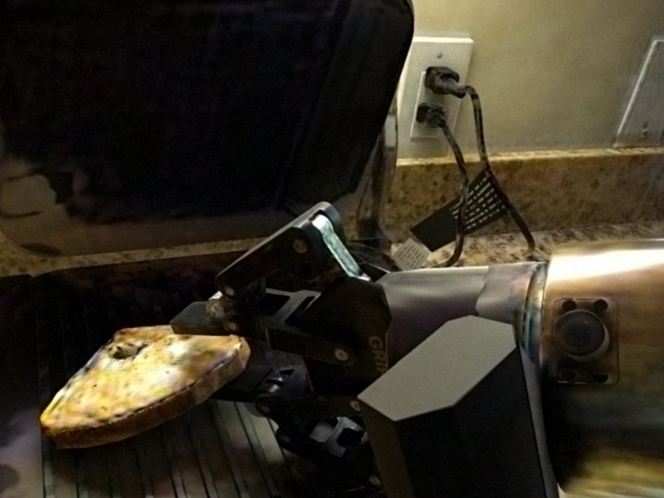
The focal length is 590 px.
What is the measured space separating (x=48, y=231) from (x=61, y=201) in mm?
30

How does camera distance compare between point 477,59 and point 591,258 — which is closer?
point 591,258

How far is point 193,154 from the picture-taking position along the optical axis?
1.358 ft

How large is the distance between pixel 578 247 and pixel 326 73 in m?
0.250

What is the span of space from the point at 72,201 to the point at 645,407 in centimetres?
37.4

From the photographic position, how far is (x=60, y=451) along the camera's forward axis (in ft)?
0.939

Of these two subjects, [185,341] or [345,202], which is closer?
[185,341]

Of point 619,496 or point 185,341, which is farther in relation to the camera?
point 185,341

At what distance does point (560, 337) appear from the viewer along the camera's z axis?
0.545 ft

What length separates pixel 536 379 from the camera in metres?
0.175

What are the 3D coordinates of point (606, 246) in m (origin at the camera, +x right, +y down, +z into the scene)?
(0.089, -0.001, 0.193)

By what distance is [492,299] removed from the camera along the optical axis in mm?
200

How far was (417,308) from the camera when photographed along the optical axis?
211 mm

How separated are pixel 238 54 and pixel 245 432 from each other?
0.229 m

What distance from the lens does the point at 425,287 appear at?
218 millimetres

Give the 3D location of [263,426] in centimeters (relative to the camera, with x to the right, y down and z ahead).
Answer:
(-3.7, 9.7, 31.6)

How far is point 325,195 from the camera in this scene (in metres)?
0.488

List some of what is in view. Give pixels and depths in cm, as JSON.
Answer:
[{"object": "black power plug", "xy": [447, 86], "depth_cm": 56.1}]
